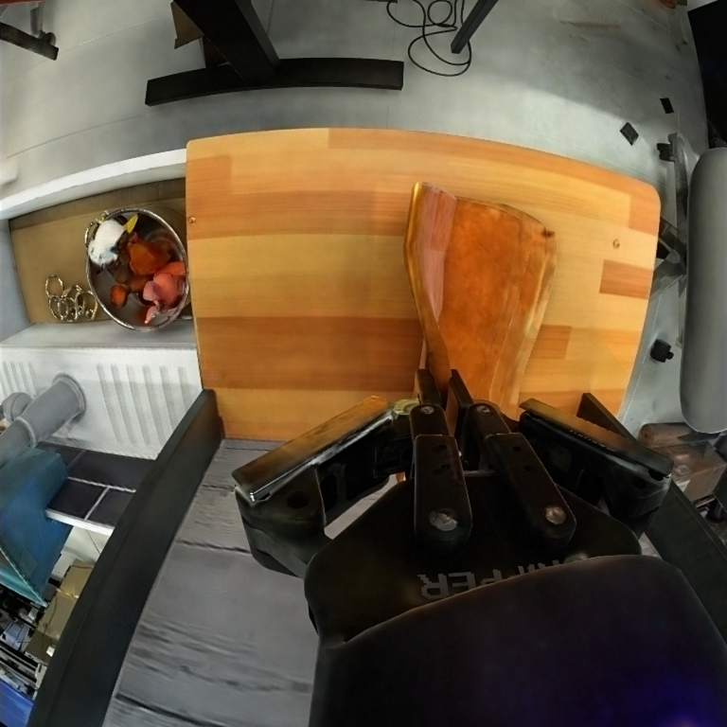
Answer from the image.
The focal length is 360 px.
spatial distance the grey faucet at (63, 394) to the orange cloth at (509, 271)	15.8 in.
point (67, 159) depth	25.3 in.
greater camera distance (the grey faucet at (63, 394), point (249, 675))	The grey faucet at (63, 394).
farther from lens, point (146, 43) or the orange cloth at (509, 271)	Point (146, 43).
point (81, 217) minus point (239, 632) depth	5.9 in.
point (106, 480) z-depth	10.5 in.
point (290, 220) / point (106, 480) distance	11.2 in.
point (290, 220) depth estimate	9.2 in.
